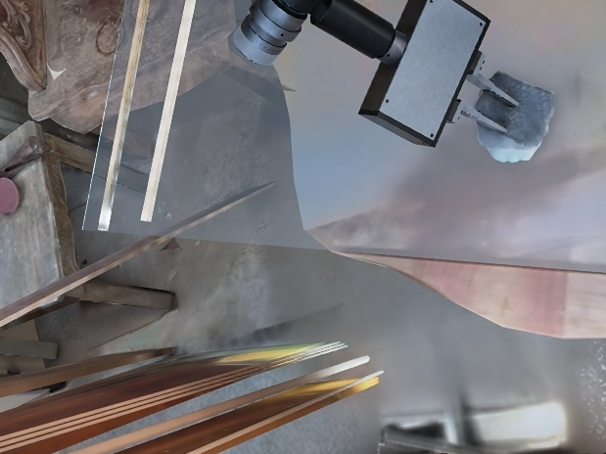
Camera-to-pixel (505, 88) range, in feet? 3 ft.
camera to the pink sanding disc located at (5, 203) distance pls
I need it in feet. 6 ft.
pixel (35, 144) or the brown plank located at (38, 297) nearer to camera The brown plank located at (38, 297).
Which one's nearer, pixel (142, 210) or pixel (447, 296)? Pixel (447, 296).
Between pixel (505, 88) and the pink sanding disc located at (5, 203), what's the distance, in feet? 4 ft.
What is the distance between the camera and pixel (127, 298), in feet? 7 ft.
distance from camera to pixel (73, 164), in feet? 7 ft.
